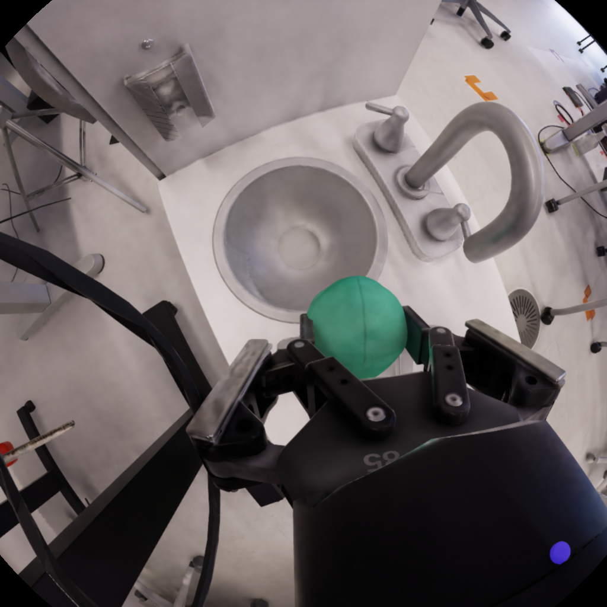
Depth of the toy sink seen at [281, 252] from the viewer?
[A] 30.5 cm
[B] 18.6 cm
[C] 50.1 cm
[A] 30.5 cm
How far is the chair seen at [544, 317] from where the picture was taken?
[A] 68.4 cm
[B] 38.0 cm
[A] 68.4 cm
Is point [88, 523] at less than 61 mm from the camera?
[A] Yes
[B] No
[B] No
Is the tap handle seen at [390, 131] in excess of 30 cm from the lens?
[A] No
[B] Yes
[A] No
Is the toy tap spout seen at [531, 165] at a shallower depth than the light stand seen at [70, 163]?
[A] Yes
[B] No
[A] Yes
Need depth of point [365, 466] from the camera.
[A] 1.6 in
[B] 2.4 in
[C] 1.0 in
[B] 2.4 in
